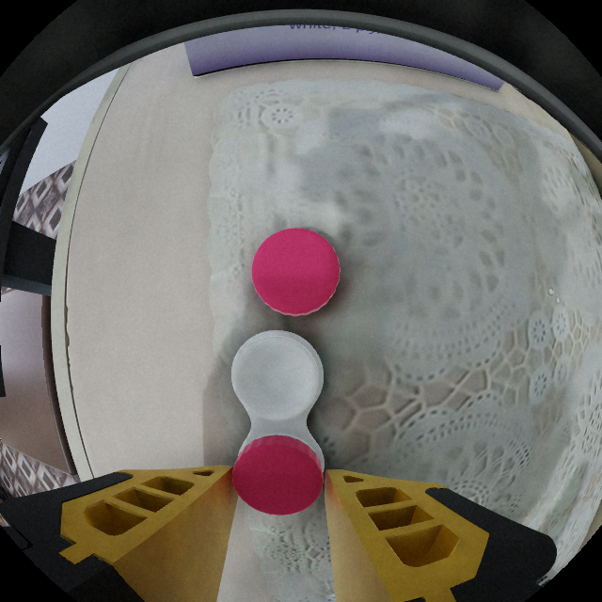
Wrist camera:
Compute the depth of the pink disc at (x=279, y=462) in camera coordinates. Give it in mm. 64 millimetres
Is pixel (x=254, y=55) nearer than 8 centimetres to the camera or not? No
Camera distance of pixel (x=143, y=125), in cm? 9.9 centimetres
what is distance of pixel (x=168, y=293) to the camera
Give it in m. 0.087 metres
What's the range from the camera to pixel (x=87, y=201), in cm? 9.3 centimetres
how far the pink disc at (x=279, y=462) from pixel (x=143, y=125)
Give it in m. 0.166 metres
